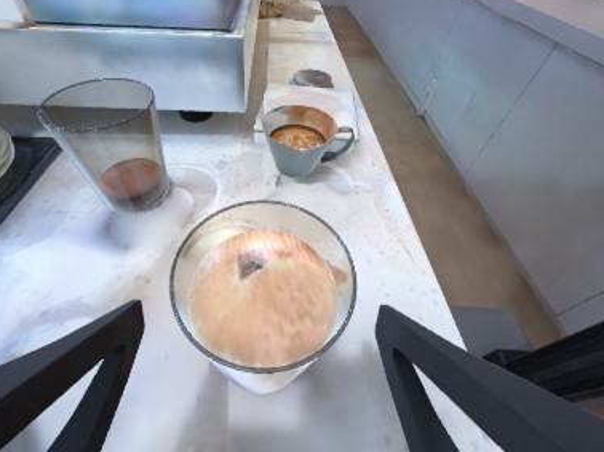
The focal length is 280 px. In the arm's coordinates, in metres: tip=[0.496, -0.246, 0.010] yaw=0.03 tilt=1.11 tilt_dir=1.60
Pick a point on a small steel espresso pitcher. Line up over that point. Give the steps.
Small steel espresso pitcher: pixel (290, 149)
Going straight down, the gripper lands at: (261, 331)
Error right in the image ≈ 0.022 m
Error up in the image ≈ 0.160 m
Image right, in the arm's axes = (cos(yaw), sin(yaw)) = (cos(0.03), sin(0.03)) = (1.000, 0.030)
Image up, in the arm's axes = (-sin(yaw), cos(yaw)) = (-0.030, 1.000)
Move = error right × image right + error up × image up = 0.022 × (1.000, 0.030) + 0.160 × (-0.030, 1.000) = (0.017, 0.161) m
Target = tip + move = (0.496, -0.246) + (0.017, 0.161) = (0.513, -0.085) m
Length of the move = √(0.017² + 0.161²) = 0.162 m
Lined up to begin with (within 0.02 m)? 0.162 ≥ 0.02, so no
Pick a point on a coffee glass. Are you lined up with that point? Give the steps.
Coffee glass: pixel (270, 261)
Going straight down, the gripper lands at: (261, 331)
Error right in the image ≈ 0.004 m
Error up in the image ≈ 0.034 m
Image right, in the arm's axes = (cos(yaw), sin(yaw)) = (cos(0.03), sin(0.03)) = (1.000, 0.030)
Image up, in the arm's axes = (-sin(yaw), cos(yaw)) = (-0.030, 1.000)
Move = error right × image right + error up × image up = 0.004 × (1.000, 0.030) + 0.034 × (-0.030, 1.000) = (0.003, 0.034) m
Target = tip + move = (0.496, -0.246) + (0.003, 0.034) = (0.499, -0.212) m
Length of the move = √(0.003² + 0.034²) = 0.034 m
Lined up (within 0.02 m)? 0.034 ≥ 0.02, so no
